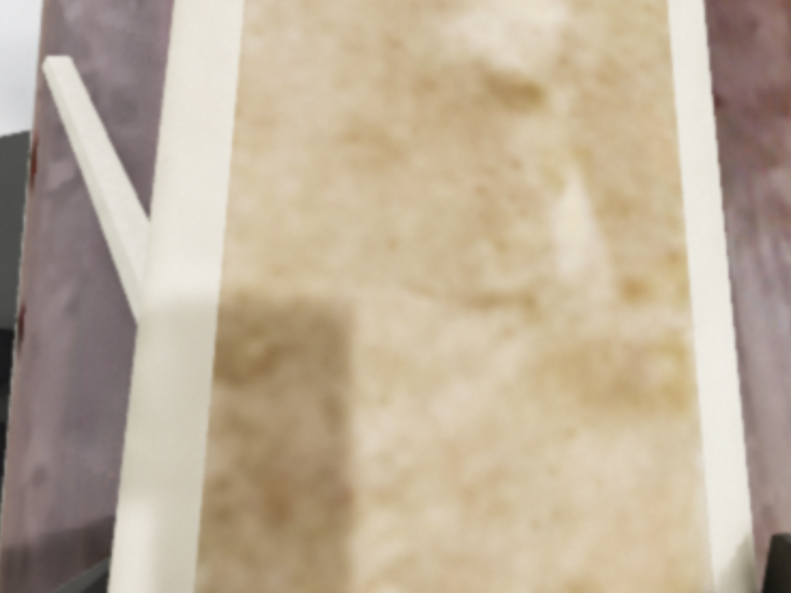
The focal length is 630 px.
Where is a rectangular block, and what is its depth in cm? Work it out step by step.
Position in the image: (439, 331)
Edge pixels: (148, 237), (730, 302)
Apparent span = √((730 − 148)² + (302 − 237)²) = 586 px
Physical span ≈ 9.3 cm
Distance = focal length × physical span ÷ apparent span = 630 × 9.3 ÷ 586 = 10.0 cm
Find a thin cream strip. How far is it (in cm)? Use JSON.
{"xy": [69, 97], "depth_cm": 16.9}
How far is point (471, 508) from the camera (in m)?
0.092
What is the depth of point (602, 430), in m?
0.100
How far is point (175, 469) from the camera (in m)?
0.083
